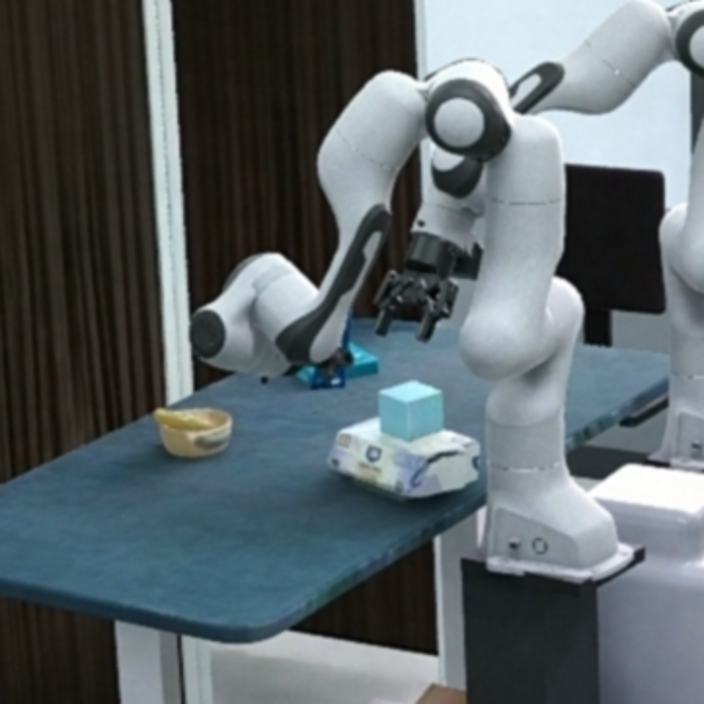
Range to the beige bowl seen at 174,437, in m?
Answer:
4.47
Depth of the light blue cube block seen at 410,420 from the viewer, in m?
Answer:
4.24
How far is the point at 30,389 beyond the point at 463,108 as seen from the camera, in m?
Answer:
1.07
Give the depth of the point at 435,703 relative to the camera. Use m.
Answer:
4.14
Quick one: the point at 648,515 nearer the lens than the point at 375,34? Reply YES or NO.
Answer:
YES.
If I drew a straight line from the point at 285,490 to the beige bowl seen at 174,437, how long would it be, in m?
Answer:
0.25
